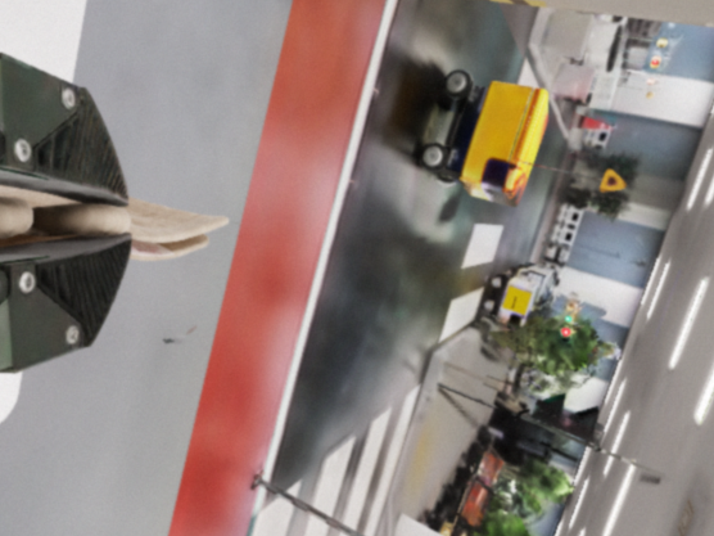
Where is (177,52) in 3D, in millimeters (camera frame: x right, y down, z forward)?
(-573, -674, 1725)

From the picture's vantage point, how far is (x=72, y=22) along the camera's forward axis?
560 millimetres

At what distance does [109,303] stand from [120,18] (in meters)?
1.613

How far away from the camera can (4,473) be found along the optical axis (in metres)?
1.620

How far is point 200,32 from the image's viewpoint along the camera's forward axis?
1.788 meters

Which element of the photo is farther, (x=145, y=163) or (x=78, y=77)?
(x=145, y=163)

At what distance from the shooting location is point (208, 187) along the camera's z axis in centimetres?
205.8

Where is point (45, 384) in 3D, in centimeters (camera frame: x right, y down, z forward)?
(-95.2, 35.1, 165.6)

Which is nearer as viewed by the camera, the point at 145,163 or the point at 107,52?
the point at 107,52

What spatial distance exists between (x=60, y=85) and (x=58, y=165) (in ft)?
0.065

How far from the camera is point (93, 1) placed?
1418 millimetres

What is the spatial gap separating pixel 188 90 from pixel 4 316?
1862mm

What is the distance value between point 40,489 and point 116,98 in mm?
1252

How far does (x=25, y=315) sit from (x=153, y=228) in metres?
0.113

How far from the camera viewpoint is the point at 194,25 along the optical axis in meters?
1.753

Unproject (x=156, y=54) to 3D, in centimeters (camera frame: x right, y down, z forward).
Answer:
(-61.5, -63.9, 165.2)

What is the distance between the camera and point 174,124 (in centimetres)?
180.4

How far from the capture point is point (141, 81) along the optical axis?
1.635m

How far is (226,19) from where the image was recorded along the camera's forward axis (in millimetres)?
1875

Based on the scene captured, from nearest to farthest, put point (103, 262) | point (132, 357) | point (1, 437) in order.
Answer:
point (103, 262) < point (1, 437) < point (132, 357)

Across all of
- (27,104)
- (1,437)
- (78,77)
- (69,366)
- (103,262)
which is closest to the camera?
(27,104)

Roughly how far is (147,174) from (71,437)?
90.2cm

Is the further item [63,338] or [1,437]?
[1,437]
